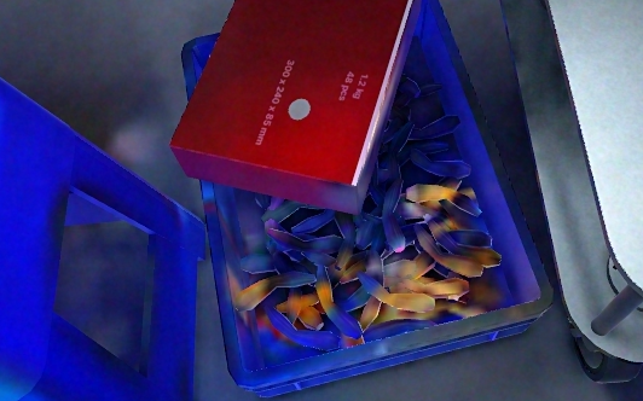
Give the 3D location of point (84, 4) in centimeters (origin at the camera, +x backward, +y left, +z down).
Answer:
(-129.1, 45.5, -37.7)

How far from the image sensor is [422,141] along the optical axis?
99.6 centimetres

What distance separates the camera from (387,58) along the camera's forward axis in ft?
2.932

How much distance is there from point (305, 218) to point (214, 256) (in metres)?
0.156

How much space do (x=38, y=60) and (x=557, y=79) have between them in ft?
3.039

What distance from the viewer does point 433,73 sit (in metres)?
1.089

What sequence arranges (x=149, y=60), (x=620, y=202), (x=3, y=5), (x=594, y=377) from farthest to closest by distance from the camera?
(x=3, y=5), (x=149, y=60), (x=594, y=377), (x=620, y=202)

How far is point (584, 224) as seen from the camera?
2.378 feet

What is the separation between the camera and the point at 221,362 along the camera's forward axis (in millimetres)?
950

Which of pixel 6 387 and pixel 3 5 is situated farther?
pixel 3 5

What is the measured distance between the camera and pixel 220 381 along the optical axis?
939 millimetres

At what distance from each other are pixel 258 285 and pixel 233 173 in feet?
0.500

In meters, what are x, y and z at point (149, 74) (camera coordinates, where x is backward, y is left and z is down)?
(-1.199, 0.308, -0.227)

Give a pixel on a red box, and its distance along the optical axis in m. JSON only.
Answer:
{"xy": [288, 22], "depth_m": 0.938}

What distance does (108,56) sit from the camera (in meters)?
1.227

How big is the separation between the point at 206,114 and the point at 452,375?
0.494 metres

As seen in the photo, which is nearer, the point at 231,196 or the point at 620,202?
the point at 620,202

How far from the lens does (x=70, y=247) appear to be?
1.058 metres
